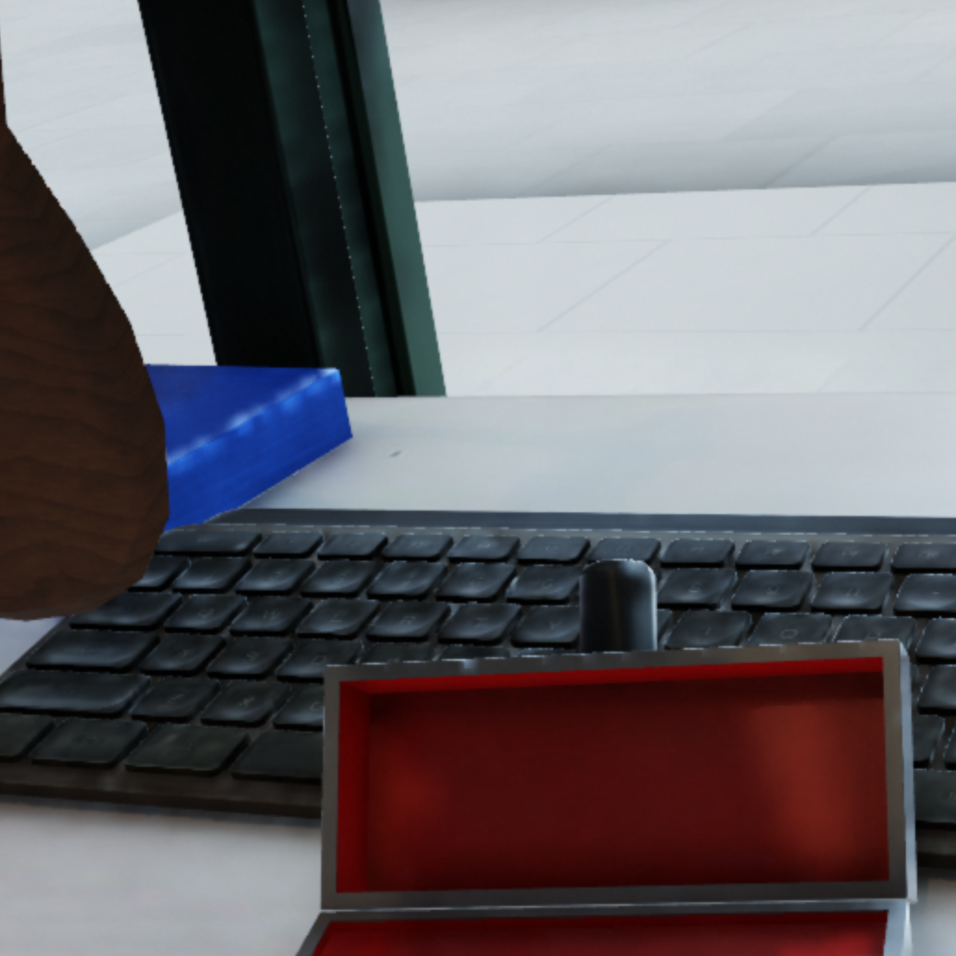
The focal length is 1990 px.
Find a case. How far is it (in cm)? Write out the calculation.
Position in the image: (646, 867)
Edge pixels: (321, 856), (914, 860)
Apparent size = sqrt((914 - 321)^2 + (860 - 856)^2) = 593 px
True size: about 10.5 cm
Depth = focal length * true size / apparent size = 1990 * 10.5 / 593 = 35.2 cm
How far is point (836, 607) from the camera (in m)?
0.443
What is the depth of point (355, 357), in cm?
75.6
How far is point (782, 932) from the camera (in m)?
0.332
